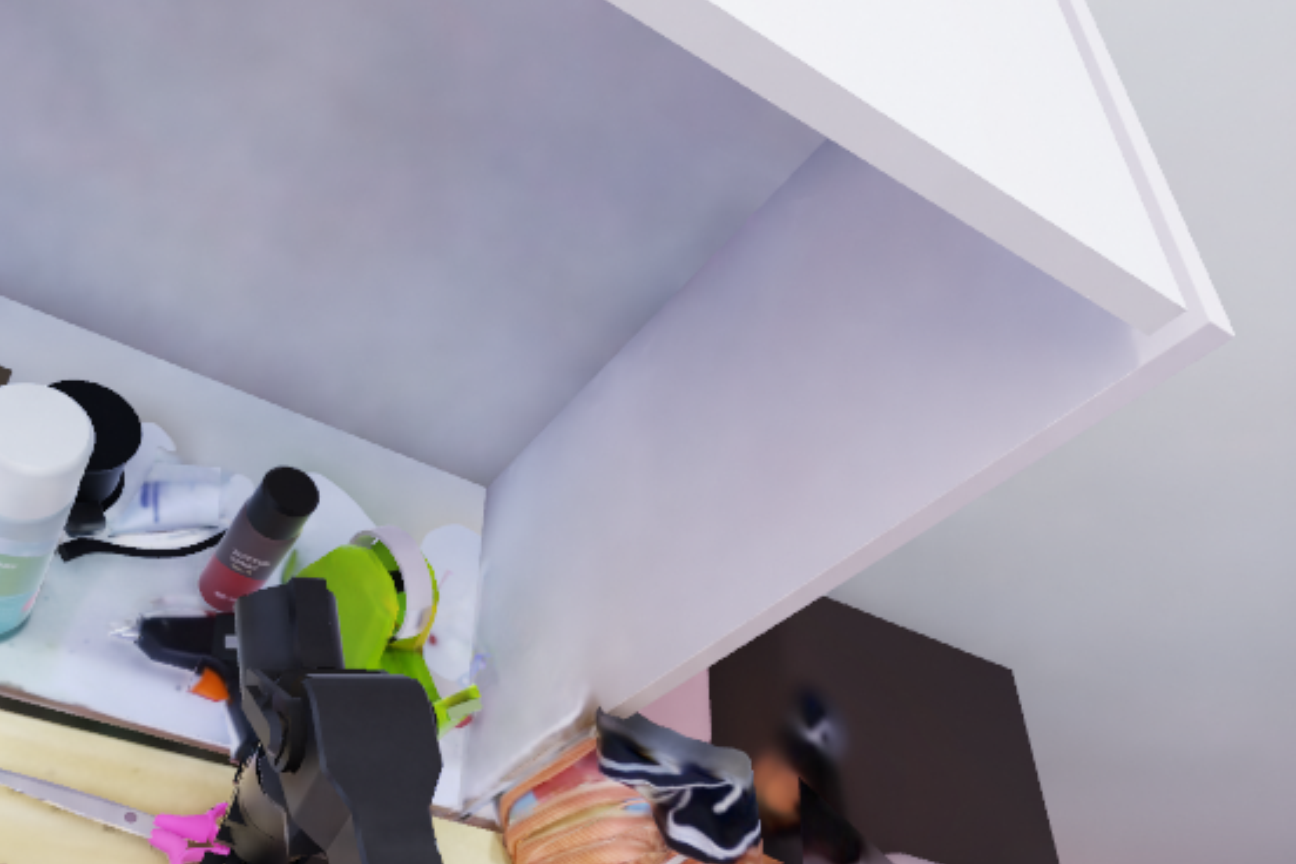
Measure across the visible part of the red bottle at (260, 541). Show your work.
True size ≈ 4.1 cm
Edges: (232, 522), (283, 556)
Size in pixels = √((283 - 232)² + (556 - 522)²) = 61 px
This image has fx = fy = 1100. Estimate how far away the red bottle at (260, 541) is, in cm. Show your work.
Distance from the camera = focal length × true size / size in pixels = 1100 × 4.1 / 61 = 73.9 cm
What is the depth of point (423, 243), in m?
0.793
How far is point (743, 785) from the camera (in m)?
0.738
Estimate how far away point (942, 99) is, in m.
0.386
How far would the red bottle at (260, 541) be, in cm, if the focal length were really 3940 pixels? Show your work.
Distance from the camera = focal length × true size / size in pixels = 3940 × 4.1 / 61 = 264.8 cm
